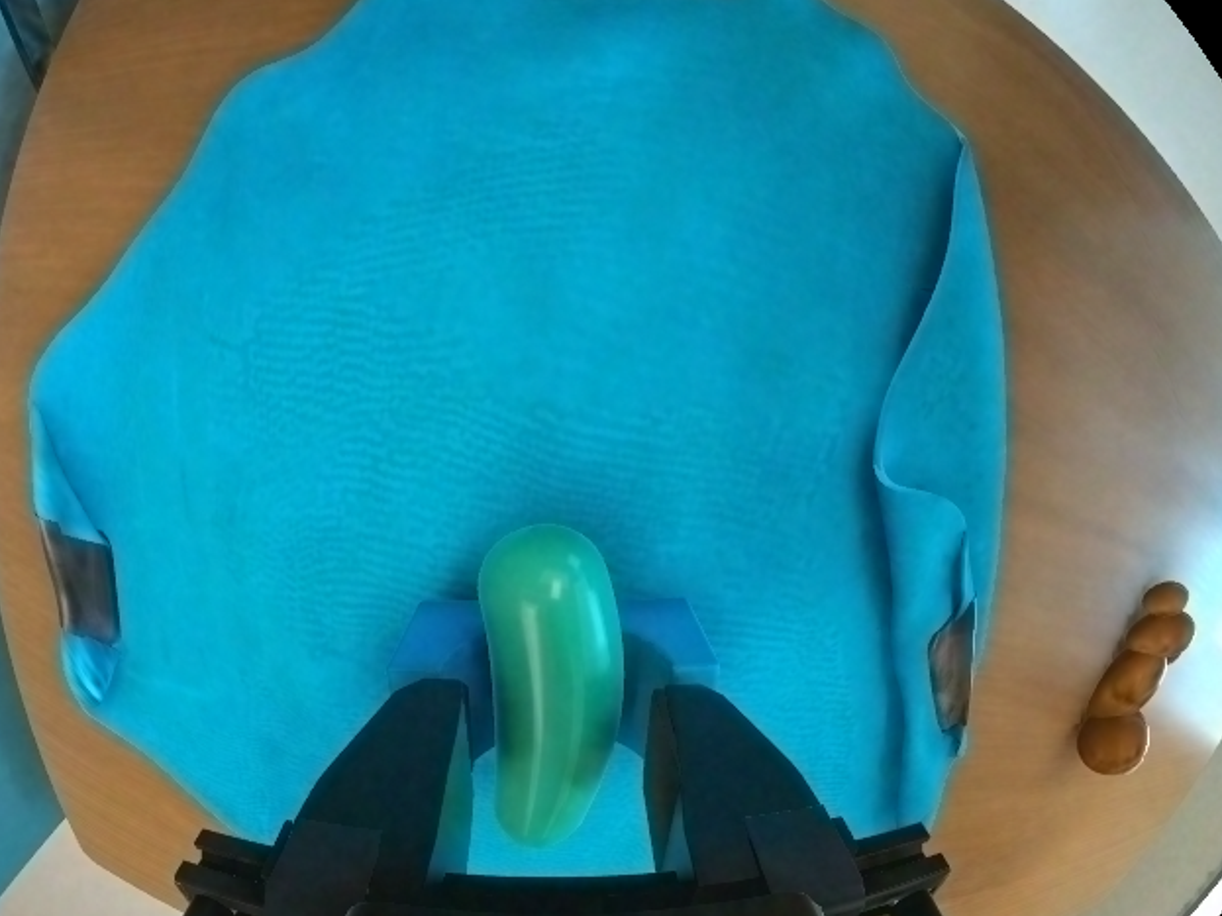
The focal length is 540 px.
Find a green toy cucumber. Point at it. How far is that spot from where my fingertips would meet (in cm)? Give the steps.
Where the fingertips would meet: pixel (559, 722), depth ~ 9.2 cm
Green toy cucumber: pixel (565, 620), depth ~ 8.1 cm
Ahead = object depth - fingertip depth = 8.1 - 9.2 = -1.1 cm
Right of the fingertips ~ 0.1 cm
Down from the fingertips ~ -2.2 cm
Straight-line distance = sqrt(ahead**2 + right**2 + down**2) = sqrt((-1.1)**2 + 0.1**2 + (-2.2)**2) = 2.5 cm
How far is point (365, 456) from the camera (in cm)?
11.1
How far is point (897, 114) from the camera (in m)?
0.09
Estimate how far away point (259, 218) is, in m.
0.10
